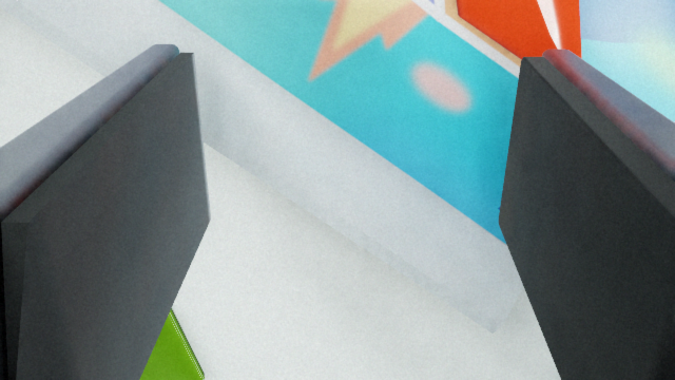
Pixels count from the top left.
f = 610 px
Input: camera to the spot at pixel (277, 101) distance pls
(in mm)
Output: Approx. 117 mm
Input: If I'm looking through this camera, how far away is the spot at pixel (226, 10)? (in mm)
Output: Approx. 111 mm
Input: The spot at pixel (187, 316) closer than the spot at pixel (257, 157)? Return a boolean.
Output: False
